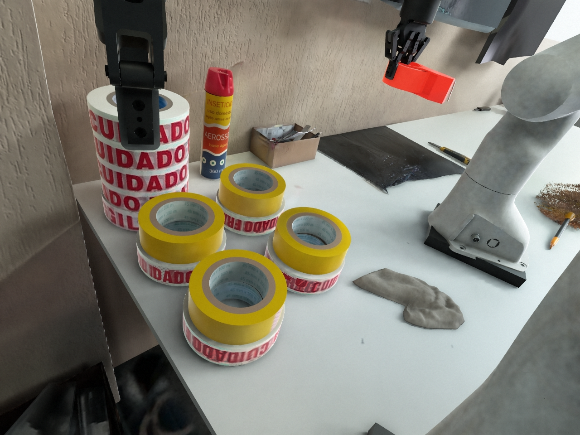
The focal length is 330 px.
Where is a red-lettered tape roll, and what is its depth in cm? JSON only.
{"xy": [171, 154], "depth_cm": 52.2}
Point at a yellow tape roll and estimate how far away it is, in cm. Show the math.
Location: (249, 319)
Opposite edges: (188, 297), (285, 297)
Apparent span = 285 − 188 = 97 px
Real span ≈ 12.2 cm
Depth = focal length × real span / apparent span = 330 × 12.2 / 97 = 41.5 cm
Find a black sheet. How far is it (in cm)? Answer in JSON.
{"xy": [402, 157], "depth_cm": 110.4}
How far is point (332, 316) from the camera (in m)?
0.523
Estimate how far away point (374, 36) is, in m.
0.989
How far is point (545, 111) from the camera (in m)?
0.502
